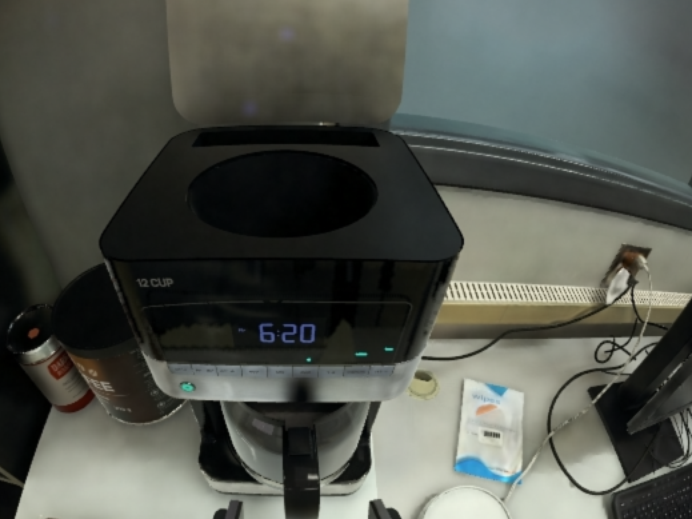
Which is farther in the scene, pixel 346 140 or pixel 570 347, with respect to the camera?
pixel 570 347

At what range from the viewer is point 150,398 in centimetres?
41.1

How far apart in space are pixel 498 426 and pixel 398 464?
209 mm

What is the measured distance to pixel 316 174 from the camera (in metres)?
0.288

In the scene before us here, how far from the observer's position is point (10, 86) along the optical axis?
314 mm

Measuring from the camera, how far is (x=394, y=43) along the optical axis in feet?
0.970

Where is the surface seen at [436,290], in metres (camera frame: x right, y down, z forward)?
(0.049, 0.016, 0.202)

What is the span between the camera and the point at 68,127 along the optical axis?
370 millimetres

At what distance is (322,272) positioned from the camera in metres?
0.183

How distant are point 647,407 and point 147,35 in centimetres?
78.9

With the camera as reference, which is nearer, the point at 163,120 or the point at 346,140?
the point at 346,140

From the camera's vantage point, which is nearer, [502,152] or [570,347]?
[502,152]

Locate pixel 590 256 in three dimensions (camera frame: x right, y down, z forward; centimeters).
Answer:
(52.7, -2.2, 71.7)

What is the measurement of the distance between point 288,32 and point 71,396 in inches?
20.50

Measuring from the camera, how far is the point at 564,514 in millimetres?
493

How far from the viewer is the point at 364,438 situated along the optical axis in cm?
41.3

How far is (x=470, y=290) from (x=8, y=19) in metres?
0.841

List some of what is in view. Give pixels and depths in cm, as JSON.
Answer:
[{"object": "black monitor", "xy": [635, 411], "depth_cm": 66.0}, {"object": "black keyboard", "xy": [639, 514], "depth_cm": 46.0}]
